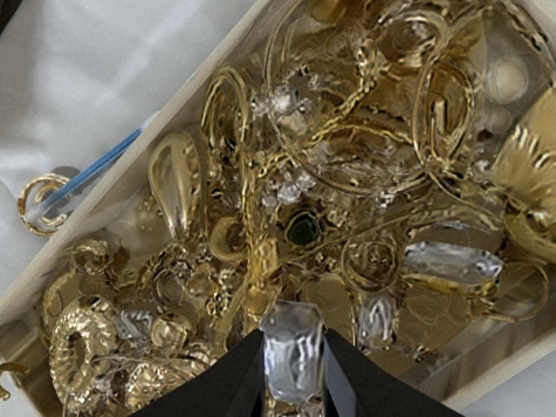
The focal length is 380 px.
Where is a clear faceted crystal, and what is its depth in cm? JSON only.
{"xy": [295, 375], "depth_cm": 9.0}
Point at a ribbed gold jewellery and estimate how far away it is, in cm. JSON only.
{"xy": [63, 360], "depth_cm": 14.6}
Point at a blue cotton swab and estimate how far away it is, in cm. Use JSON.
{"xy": [123, 147], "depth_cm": 14.1}
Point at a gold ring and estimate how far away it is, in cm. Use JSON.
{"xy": [28, 190], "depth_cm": 15.5}
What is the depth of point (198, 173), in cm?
12.4
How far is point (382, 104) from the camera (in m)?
0.108
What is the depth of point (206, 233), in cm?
13.4
